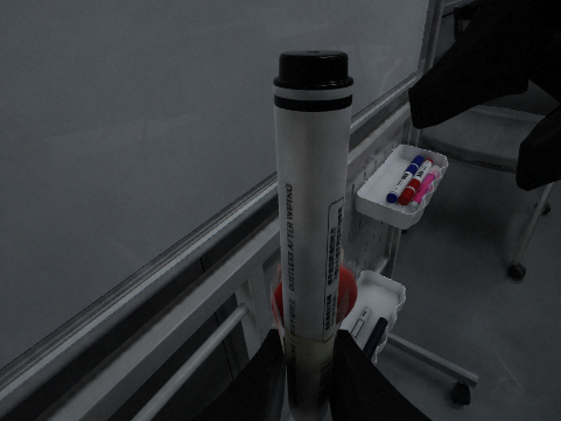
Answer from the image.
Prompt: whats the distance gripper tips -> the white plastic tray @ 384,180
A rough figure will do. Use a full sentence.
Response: The distance separating the white plastic tray @ 384,180 from the fingertips is 45 centimetres.

